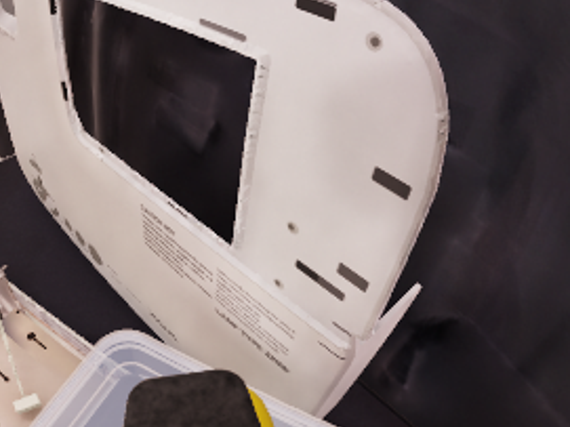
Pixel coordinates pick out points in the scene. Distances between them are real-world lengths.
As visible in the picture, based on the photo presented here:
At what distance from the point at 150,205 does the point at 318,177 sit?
0.10 m

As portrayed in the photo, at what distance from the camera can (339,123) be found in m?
0.12

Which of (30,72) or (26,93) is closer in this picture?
(30,72)

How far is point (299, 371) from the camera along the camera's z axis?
0.19 meters

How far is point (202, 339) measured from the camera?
24.1 centimetres

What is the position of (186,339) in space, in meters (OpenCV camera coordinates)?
(-0.055, 0.071, 0.258)

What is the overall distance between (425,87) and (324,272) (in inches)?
2.84

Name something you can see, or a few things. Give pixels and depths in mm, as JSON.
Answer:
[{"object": "white projector top cover", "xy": [367, 102], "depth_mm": 117}]

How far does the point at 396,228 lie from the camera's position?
0.13 m

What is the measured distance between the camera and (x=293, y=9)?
0.384 feet

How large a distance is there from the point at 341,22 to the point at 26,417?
21.9 centimetres

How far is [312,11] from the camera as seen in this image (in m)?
0.11

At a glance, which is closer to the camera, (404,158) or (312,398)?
(404,158)

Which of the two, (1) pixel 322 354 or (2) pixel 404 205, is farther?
(1) pixel 322 354

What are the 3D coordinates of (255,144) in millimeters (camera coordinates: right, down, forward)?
(-9, -22, 148)

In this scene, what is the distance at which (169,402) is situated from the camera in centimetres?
9.8

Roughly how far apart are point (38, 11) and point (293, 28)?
154mm

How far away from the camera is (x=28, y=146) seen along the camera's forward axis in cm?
31.4
